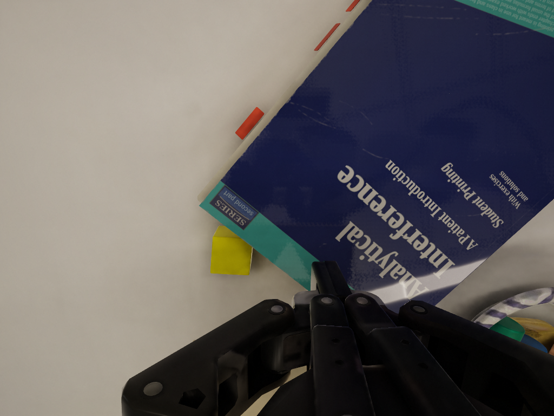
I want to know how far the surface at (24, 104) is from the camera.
~24.3 centimeters

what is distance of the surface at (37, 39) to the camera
~23.2 centimeters

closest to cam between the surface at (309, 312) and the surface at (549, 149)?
the surface at (309, 312)

